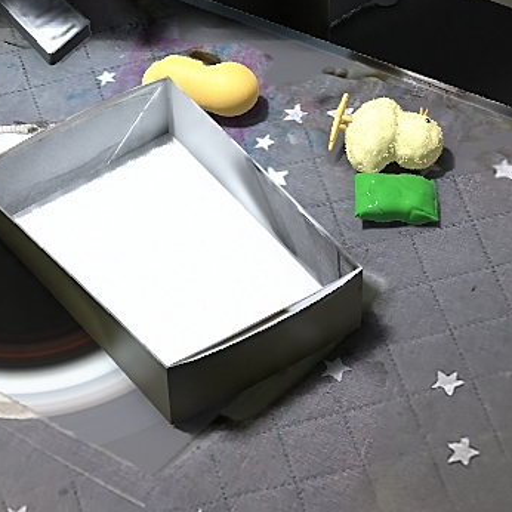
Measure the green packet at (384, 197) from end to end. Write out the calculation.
True span ~ 6.6 cm
Endpoints: (355, 196), (436, 200)
Apparent span = sqrt((436 - 355)**2 + (200 - 196)**2) = 81 px
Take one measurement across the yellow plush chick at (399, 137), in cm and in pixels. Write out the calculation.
True span ~ 9.2 cm
Endpoints: (331, 130), (442, 142)
Apparent span = sqrt((442 - 331)**2 + (142 - 130)**2) = 112 px
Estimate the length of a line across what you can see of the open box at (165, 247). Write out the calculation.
True span ~ 19.7 cm
Endpoints: (80, 325), (257, 164)
Apparent span = sqrt((257 - 80)**2 + (325 - 164)**2) = 239 px
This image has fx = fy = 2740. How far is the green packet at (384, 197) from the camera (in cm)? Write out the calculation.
Depth = focal length * true span / apparent span = 2740 * 6.6 / 81 = 223.3 cm
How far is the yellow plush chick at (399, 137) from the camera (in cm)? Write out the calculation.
Depth = focal length * true span / apparent span = 2740 * 9.2 / 112 = 225.1 cm
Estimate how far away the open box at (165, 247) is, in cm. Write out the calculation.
Depth = focal length * true span / apparent span = 2740 * 19.7 / 239 = 225.8 cm
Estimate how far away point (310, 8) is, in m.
2.611
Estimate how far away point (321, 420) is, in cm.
209.3
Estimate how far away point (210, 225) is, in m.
2.239
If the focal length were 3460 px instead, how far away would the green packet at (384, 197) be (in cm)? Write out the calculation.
Depth = focal length * true span / apparent span = 3460 * 6.6 / 81 = 281.9 cm
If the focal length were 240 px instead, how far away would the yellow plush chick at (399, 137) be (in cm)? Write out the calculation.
Depth = focal length * true span / apparent span = 240 * 9.2 / 112 = 19.7 cm
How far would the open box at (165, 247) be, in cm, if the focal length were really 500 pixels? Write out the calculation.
Depth = focal length * true span / apparent span = 500 * 19.7 / 239 = 41.2 cm
